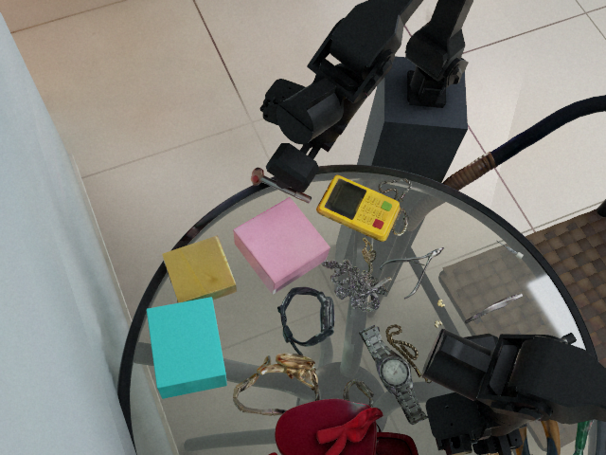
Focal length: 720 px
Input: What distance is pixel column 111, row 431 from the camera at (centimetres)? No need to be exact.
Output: 77 cm.
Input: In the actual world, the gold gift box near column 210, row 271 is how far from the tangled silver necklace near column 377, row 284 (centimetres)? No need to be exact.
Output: 24 cm.
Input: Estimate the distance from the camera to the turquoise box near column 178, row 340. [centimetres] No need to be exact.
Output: 93 cm.
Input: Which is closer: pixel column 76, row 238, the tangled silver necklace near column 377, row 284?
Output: The tangled silver necklace near column 377, row 284.
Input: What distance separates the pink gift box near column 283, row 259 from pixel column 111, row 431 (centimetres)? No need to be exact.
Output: 34 cm.
